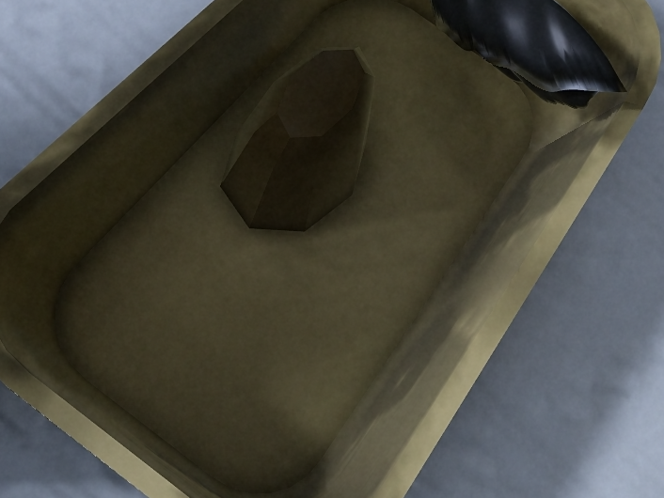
How much distance separates the camera from point [466, 132]?
[a] 34.6 cm
[b] 8.8 cm
[c] 17.4 cm
[a] 34.6 cm

Depth to point [493, 272], please.
[a] 29.5 cm
[b] 2.9 cm
[c] 6.3 cm
[d] 13.6 cm
[a] 29.5 cm

Determine whether point [30, 190] is located at a distance greater than 50 cm from the camera.
[a] Yes
[b] No
[b] No

Camera distance of point [500, 2]?
[a] 50.9 cm
[b] 28.8 cm
[b] 28.8 cm

